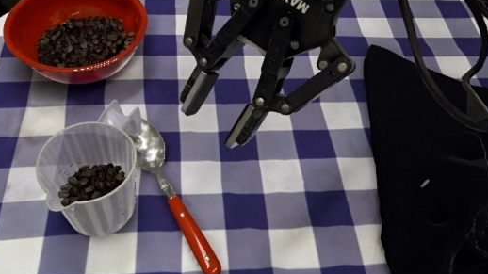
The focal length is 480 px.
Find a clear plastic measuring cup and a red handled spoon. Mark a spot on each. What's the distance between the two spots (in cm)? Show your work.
Clear plastic measuring cup: pixel (51, 158), depth ≈ 42.8 cm
Red handled spoon: pixel (206, 262), depth ≈ 43.7 cm
Gap across the image ≈ 16.9 cm
Depth gap = 43.7 - 42.8 = 0.9 cm
Straight-line distance = √(gap across the image² + depth gap²) = √(16.9² + 0.9²) = 16.9 cm
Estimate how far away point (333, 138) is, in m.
0.549
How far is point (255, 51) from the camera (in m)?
0.632
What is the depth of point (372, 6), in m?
0.710
